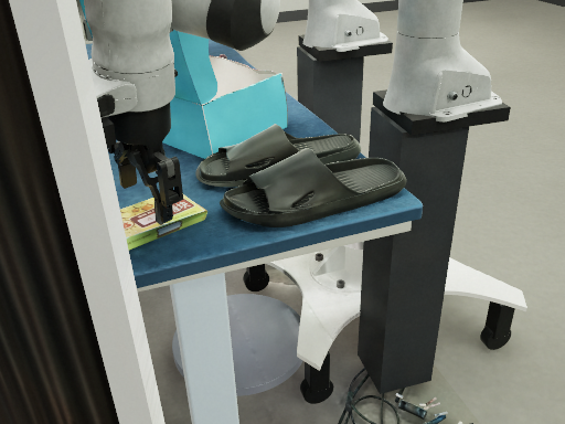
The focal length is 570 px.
the dark slide sandal at column 284, row 199 depth (from camera) = 77.4 centimetres
the spot at pixel column 209, row 268 depth (from camera) = 73.1 centimetres
distance from camera to the spot at pixel column 439, row 182 = 112.8 centimetres
real distance the dark slide sandal at column 284, row 199 to the spot at pixel column 273, row 192 = 1.8 centimetres
the spot at pixel column 273, row 192 distance from lens = 77.8 centimetres
viewer distance to the spot at pixel column 434, row 313 = 131.1 centimetres
the spot at pixel column 265, row 272 depth estimate = 177.2 centimetres
the spot at pixel column 420, row 76 range from camera = 102.2 centimetres
